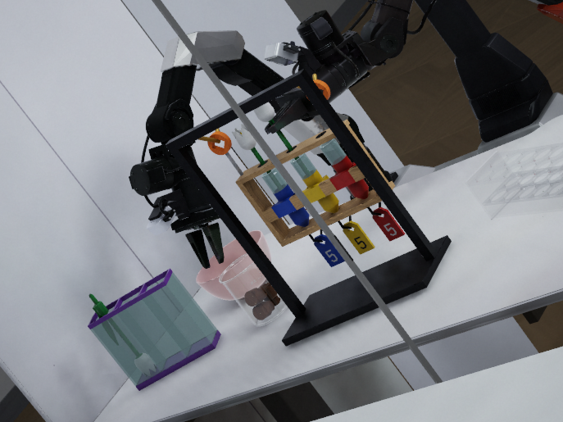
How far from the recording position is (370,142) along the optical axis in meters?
4.040

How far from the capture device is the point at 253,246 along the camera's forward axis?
2.989 m

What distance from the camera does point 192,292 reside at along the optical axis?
3.544 m

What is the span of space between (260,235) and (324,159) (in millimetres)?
280

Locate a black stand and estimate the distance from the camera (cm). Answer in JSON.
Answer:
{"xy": [329, 309], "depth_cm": 296.4}

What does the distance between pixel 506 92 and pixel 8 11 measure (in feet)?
3.019

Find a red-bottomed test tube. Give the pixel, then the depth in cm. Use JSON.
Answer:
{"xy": [338, 157], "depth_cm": 289.8}

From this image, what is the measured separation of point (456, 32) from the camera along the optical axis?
131.45 inches

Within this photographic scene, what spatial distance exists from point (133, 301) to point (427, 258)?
0.579m

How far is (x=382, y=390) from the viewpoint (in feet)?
12.584

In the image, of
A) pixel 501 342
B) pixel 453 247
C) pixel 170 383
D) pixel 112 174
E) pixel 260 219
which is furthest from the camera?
pixel 501 342

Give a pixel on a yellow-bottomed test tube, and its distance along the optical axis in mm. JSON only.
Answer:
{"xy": [303, 161], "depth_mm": 2930}

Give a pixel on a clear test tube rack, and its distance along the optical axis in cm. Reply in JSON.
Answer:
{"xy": [497, 189], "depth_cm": 289.0}

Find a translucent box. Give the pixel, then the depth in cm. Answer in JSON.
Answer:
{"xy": [173, 338], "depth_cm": 320.8}

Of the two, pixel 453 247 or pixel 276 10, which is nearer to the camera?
pixel 453 247

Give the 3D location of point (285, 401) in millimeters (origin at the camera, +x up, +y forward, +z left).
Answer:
(-333, 3275, -7)

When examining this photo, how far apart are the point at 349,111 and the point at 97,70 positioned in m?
0.692

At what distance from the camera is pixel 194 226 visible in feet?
10.777

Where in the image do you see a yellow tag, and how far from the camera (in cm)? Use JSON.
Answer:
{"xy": [360, 244], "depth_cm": 299.0}

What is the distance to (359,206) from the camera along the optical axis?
2.914 metres

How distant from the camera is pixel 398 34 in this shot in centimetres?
297.1

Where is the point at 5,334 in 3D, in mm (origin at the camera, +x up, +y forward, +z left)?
(-213, 3206, 474)

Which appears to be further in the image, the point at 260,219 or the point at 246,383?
the point at 260,219
